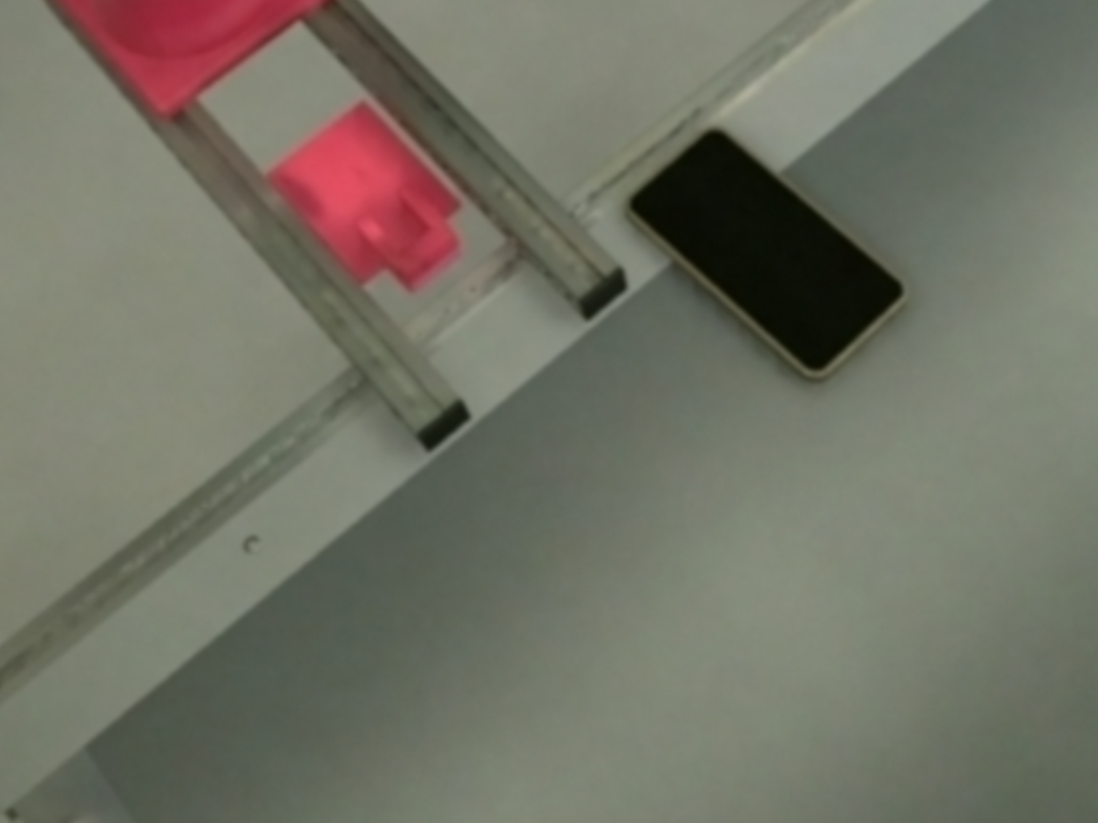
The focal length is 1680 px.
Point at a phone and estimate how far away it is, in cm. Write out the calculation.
Position in the image: (694, 223)
Edge pixels: (667, 161), (867, 341)
Size in pixels = sqrt((867 - 667)^2 + (341 - 161)^2) = 269 px
Physical size: about 15.1 cm
Depth = focal length * physical size / size in pixels = 1680 * 15.1 / 269 = 94.3 cm
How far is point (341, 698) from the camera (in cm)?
83.6
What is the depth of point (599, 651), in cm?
83.3
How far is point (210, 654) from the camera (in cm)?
85.3
